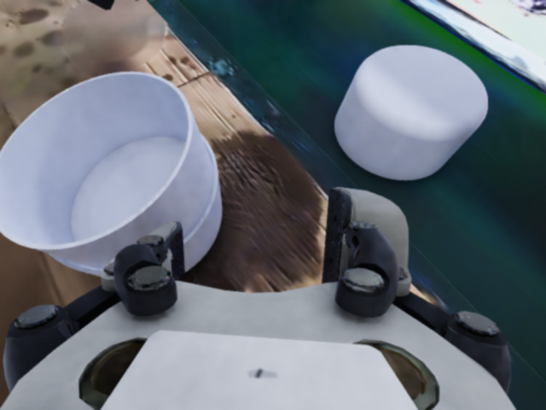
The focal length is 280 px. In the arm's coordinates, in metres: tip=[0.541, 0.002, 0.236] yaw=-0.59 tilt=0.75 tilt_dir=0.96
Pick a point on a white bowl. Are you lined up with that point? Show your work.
White bowl: pixel (132, 153)
Spot straight below the gripper: (249, 292)
Offset right in the image: about -0.129 m
Offset up in the image: about 0.139 m
Image right, in the arm's axes = (cos(yaw), sin(yaw)) = (cos(-0.59), sin(-0.59)) = (0.831, -0.556)
Image up, in the arm's axes = (-sin(yaw), cos(yaw)) = (0.556, 0.831)
Move = offset right * image right + offset up * image up = -0.129 * (0.831, -0.556) + 0.139 * (0.556, 0.831) = (-0.030, 0.187) m
Target = tip + move = (0.541, 0.002) + (-0.030, 0.187) = (0.511, 0.189) m
Distance to move = sqrt((-0.030)^2 + 0.187^2) = 0.189 m
Lined up (within 0.02 m)? 0.189 >= 0.02, so no
